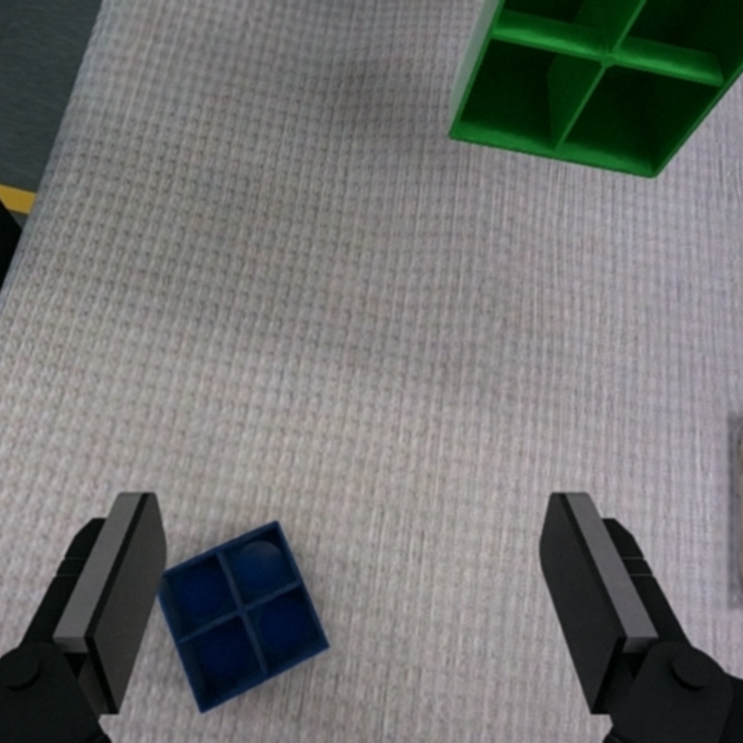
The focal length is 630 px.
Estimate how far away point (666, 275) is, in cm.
43.9
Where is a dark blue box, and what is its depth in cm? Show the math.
Position in the image: (236, 635)
Edge pixels: (211, 549), (266, 680)
Size in pixels = √((266 − 211)² + (680 − 549)²) = 142 px
Actual size ≈ 6.5 cm
Distance = focal length × actual size ÷ size in pixels = 630 × 6.5 ÷ 142 = 28.8 cm
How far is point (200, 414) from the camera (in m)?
0.370
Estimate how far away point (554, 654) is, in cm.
35.6
